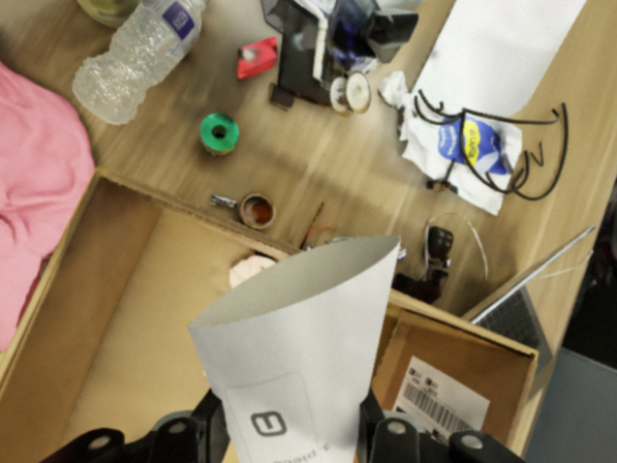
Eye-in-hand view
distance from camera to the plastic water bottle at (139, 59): 13.6 inches.
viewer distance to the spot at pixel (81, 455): 2.9 inches.
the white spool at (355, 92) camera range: 17.6 inches.
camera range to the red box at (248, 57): 16.4 inches.
